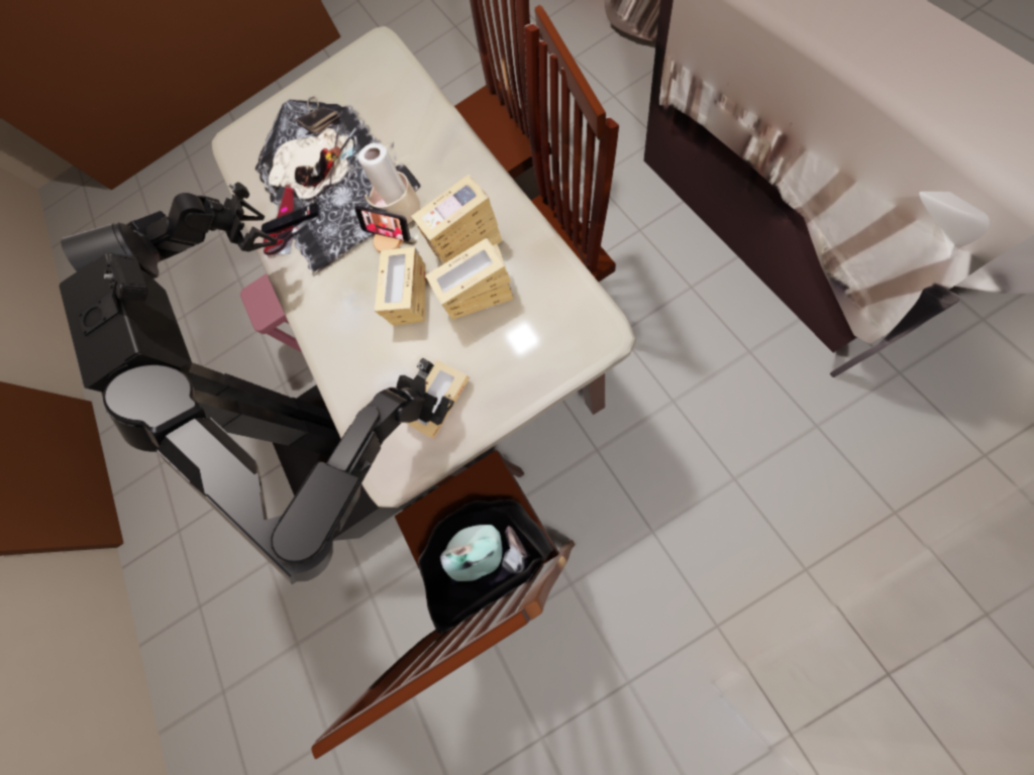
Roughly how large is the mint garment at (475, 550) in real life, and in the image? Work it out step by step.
Actual size ≈ 16.4 cm
Opposite edges: (442, 566), (500, 540)
Apparent size = √((500 - 442)² + (566 - 540)²) = 64 px
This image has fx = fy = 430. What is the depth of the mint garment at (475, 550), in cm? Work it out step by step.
Distance from the camera = focal length · actual size / apparent size = 430 · 16.4 / 64 = 110.2 cm
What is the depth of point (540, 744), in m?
1.53
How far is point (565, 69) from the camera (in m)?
1.01
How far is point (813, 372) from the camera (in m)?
1.69
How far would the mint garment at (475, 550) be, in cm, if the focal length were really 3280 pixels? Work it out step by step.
Distance from the camera = focal length · actual size / apparent size = 3280 · 16.4 / 64 = 840.5 cm
